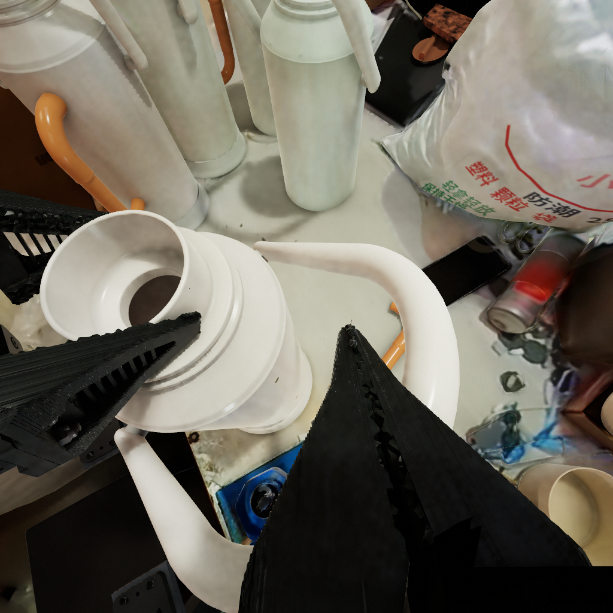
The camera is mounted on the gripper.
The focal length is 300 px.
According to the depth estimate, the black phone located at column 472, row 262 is 55cm from the camera.
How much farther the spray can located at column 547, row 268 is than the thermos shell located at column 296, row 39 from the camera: 13cm.
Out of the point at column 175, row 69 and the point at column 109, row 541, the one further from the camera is the point at column 109, row 541.
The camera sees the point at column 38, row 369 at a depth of 10cm.
